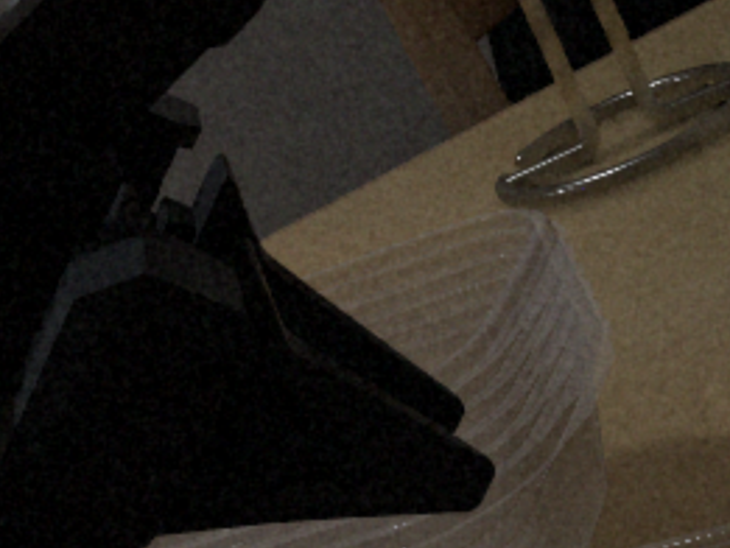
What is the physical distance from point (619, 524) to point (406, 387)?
202mm

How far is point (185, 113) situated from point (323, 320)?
69mm

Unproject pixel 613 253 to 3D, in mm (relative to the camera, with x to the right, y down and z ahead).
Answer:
(102, -9, 909)

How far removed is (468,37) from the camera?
130.1 cm

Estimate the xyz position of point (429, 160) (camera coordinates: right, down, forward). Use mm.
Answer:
(35, -62, 1208)

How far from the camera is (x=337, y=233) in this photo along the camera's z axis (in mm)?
1153

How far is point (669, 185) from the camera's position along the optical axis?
0.960 metres

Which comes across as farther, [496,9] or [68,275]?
[496,9]

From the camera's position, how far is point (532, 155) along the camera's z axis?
3.586 feet

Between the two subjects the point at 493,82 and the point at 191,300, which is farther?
the point at 493,82

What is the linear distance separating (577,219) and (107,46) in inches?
22.94

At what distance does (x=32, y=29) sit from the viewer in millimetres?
410

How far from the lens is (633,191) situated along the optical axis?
97.7 cm

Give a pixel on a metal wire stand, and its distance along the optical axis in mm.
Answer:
[720,85], 1040 mm

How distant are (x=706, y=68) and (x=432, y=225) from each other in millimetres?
154

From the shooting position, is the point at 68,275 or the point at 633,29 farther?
the point at 633,29

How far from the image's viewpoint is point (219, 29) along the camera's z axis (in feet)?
1.358

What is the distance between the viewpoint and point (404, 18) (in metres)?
1.297
